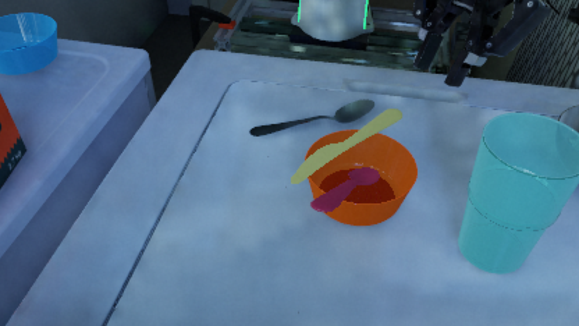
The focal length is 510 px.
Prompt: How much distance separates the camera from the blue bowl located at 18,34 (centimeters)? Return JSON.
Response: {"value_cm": 79.6}

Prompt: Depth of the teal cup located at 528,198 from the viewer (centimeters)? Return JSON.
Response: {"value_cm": 41.2}

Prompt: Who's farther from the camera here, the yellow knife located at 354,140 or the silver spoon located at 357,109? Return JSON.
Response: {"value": "silver spoon"}

